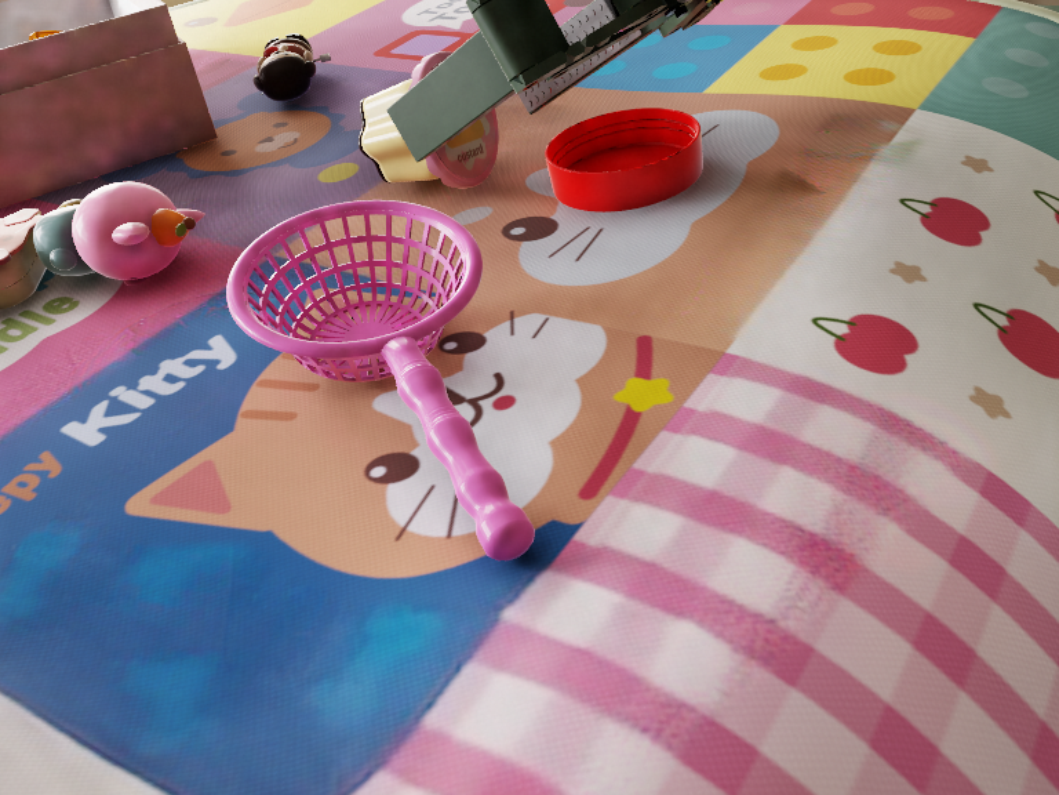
required jaw opening for the pink toy piglet - 4 cm
object length the pink toy piglet - 6 cm
far object the pink toy piglet vs the red jar lid - the red jar lid
